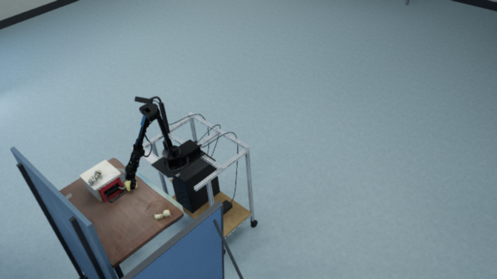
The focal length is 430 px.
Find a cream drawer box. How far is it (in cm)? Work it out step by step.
Location: (107, 177)
Opposite edges: (88, 190), (112, 166)
Size in the image = √((112 − 88)² + (190 − 166)²) = 34 px
Physical size ≈ 17.2 cm
Distance from the camera = focal length × physical size ÷ size in the image = 430 × 17.2 ÷ 34 = 217.5 cm
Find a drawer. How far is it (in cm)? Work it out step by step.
Location: (109, 191)
Opposite edges: (101, 198), (122, 185)
Size in the image = √((122 − 101)² + (198 − 185)²) = 25 px
Physical size ≈ 11.9 cm
Distance from the camera = focal length × physical size ÷ size in the image = 430 × 11.9 ÷ 25 = 204.7 cm
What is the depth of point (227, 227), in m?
2.649
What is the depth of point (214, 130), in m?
2.526
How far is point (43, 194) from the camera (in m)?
2.004
